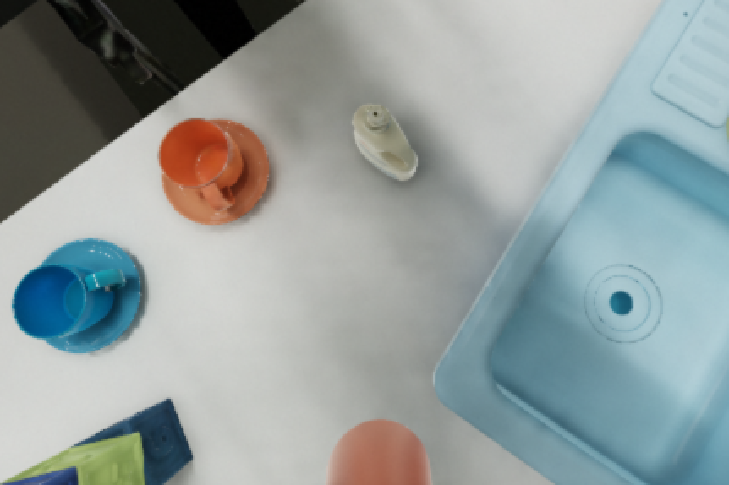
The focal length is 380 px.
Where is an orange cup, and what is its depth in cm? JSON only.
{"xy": [191, 163], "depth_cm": 34.2}
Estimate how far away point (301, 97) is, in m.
0.359
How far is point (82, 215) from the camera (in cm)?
34.9
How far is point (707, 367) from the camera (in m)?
0.283
